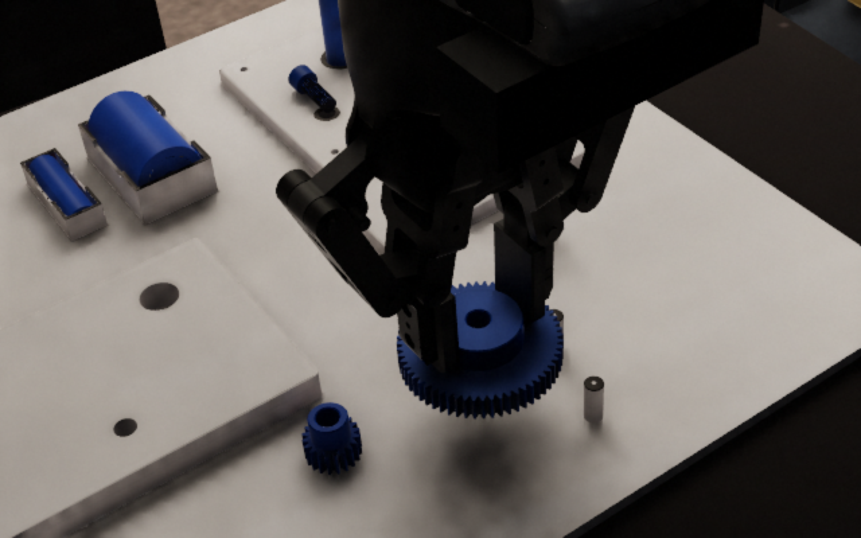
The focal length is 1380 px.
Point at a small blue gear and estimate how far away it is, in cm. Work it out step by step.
Pixel: (341, 439)
Endpoints: (324, 403), (338, 474)
Apparent size = √((338 − 324)² + (474 − 403)²) = 72 px
Physical size ≈ 2.8 cm
Depth = focal length × physical size ÷ apparent size = 1380 × 2.8 ÷ 72 = 53.7 cm
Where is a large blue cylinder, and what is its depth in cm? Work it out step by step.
Pixel: (150, 140)
Endpoints: (114, 163), (164, 117)
Apparent size = √((164 − 114)² + (163 − 117)²) = 68 px
Physical size ≈ 3.2 cm
Depth = focal length × physical size ÷ apparent size = 1380 × 3.2 ÷ 68 = 64.9 cm
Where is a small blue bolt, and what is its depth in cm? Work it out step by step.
Pixel: (312, 89)
Endpoints: (293, 69), (333, 110)
Apparent size = √((333 − 293)² + (110 − 69)²) = 57 px
Physical size ≈ 3.0 cm
Depth = focal length × physical size ÷ apparent size = 1380 × 3.0 ÷ 57 = 72.6 cm
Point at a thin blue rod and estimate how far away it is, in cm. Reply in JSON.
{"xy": [59, 183], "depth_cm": 64.3}
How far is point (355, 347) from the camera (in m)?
0.57
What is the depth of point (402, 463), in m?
0.53
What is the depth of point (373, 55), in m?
0.40
